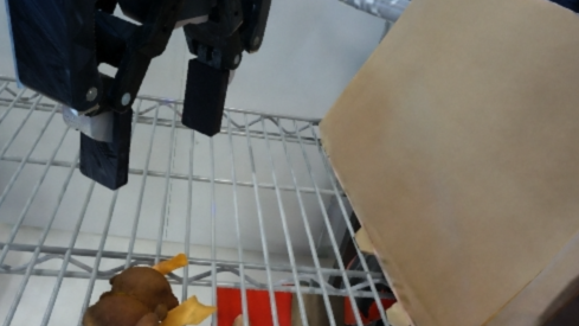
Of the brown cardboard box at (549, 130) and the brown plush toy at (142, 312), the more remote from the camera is the brown cardboard box.
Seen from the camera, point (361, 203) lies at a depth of 46.3 cm.
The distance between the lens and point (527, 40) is 38.8 cm.
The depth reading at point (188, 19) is 22.1 cm.
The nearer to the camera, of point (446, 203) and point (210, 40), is point (210, 40).
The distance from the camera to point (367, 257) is 88.9 cm.
